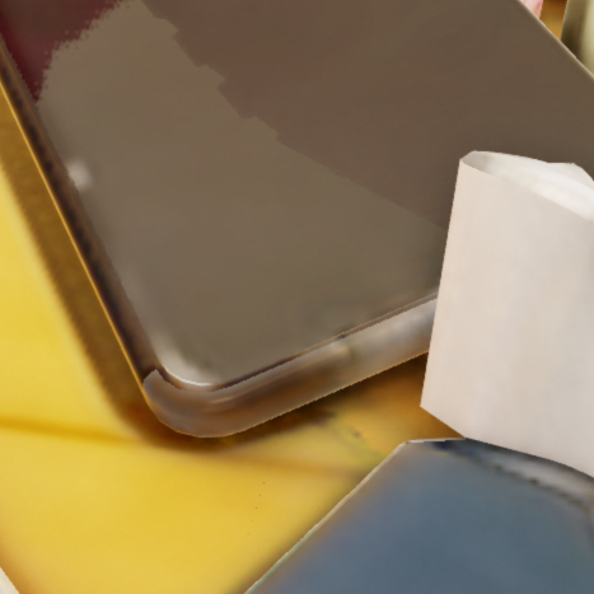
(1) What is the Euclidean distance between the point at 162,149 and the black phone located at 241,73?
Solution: 0.8 inches
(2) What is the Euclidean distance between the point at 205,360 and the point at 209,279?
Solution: 0.6 inches
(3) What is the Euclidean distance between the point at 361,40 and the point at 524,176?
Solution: 3.0 inches
